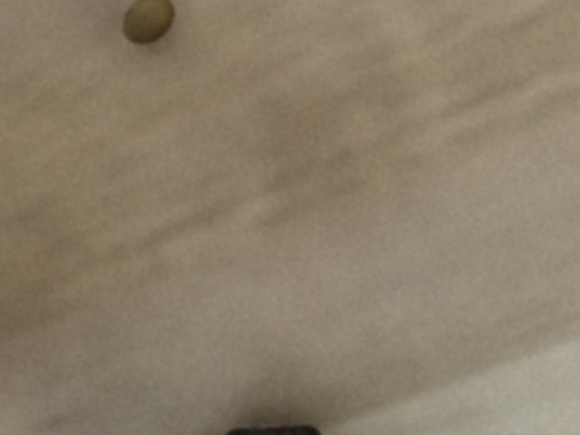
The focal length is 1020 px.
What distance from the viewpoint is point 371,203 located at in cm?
10.6

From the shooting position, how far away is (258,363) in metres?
0.116

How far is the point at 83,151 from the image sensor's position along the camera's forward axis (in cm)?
10.5

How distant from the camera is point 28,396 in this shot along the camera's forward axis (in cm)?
12.0

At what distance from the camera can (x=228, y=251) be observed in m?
0.109

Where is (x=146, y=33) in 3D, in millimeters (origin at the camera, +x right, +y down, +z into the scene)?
(-14, -17, 95)

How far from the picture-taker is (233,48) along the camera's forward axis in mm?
99

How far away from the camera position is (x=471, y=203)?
10.6 centimetres

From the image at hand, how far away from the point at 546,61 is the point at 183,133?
36 mm

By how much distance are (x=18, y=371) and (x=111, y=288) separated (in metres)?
0.017

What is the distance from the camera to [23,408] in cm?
12.0

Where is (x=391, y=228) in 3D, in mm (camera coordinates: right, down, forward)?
(11, 1, 107)

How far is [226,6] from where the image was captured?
0.097 meters

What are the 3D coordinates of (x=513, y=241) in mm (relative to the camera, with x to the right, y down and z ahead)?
(23, 2, 108)
